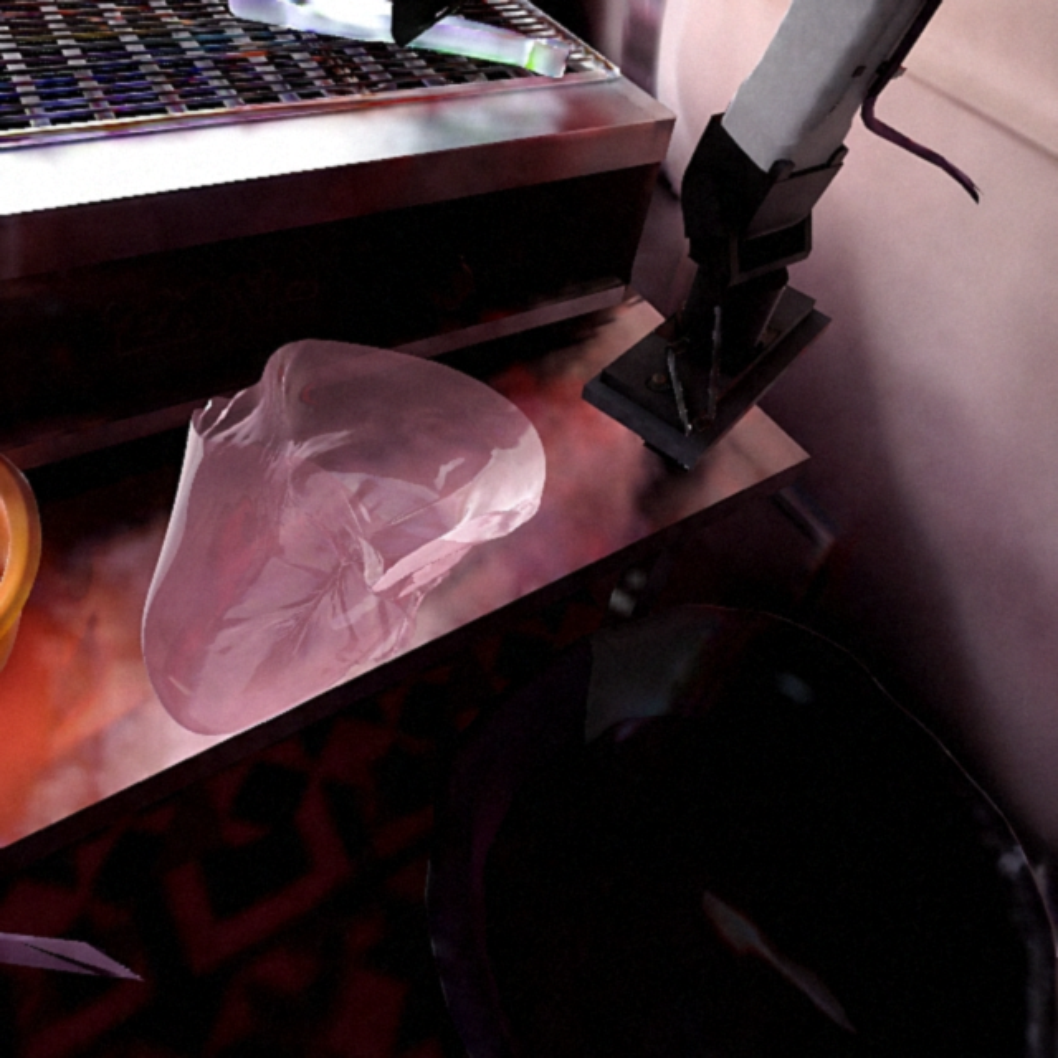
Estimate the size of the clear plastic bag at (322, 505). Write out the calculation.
Actual size ≈ 28.3 cm
Endpoints: (152, 685), (453, 368)
Size in pixels = sqrt((453 - 152)^2 + (685 - 368)^2) = 437 px
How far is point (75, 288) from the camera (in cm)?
45.0
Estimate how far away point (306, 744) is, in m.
1.204
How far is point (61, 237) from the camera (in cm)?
41.7
